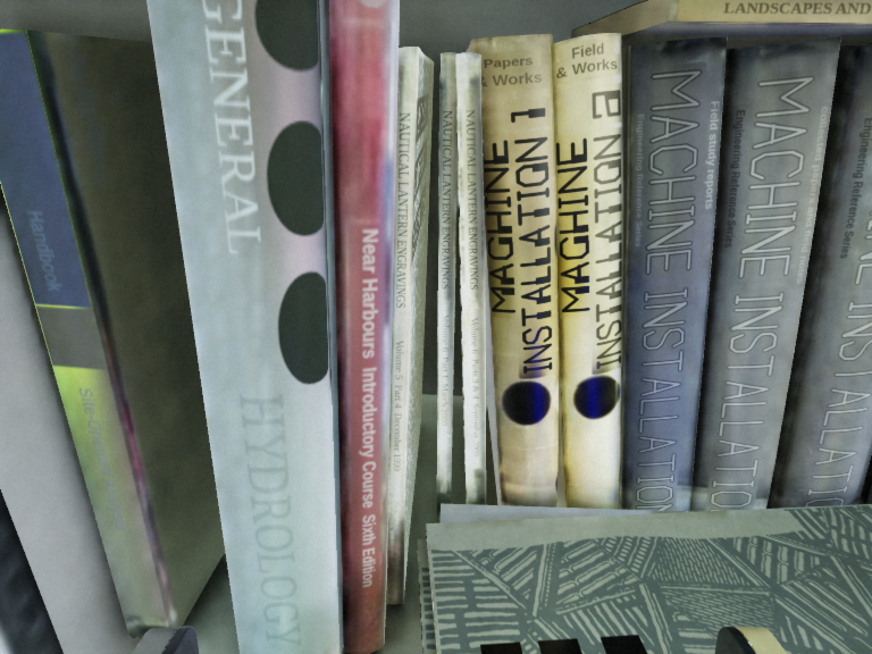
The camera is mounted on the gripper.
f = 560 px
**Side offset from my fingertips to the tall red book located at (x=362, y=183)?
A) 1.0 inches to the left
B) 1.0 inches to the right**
A

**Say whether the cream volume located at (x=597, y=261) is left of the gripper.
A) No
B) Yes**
A

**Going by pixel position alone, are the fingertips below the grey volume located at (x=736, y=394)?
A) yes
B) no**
A

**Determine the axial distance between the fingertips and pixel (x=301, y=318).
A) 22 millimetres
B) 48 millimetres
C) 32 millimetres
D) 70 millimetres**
D

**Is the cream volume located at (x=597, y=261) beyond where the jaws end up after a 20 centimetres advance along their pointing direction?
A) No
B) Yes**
A

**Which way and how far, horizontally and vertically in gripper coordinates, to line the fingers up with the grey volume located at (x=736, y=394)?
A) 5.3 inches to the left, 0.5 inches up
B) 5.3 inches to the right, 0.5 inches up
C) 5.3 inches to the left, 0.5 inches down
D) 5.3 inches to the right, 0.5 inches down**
D

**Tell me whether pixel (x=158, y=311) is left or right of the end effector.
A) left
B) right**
A

